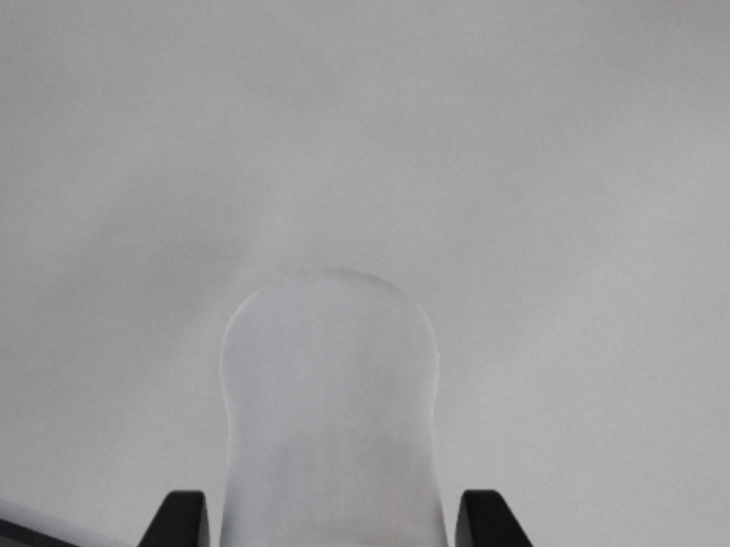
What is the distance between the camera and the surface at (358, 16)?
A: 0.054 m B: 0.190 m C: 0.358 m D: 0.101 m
B: 0.190 m

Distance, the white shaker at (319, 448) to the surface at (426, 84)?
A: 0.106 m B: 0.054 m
A: 0.106 m

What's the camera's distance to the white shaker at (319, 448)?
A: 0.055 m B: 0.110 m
B: 0.110 m

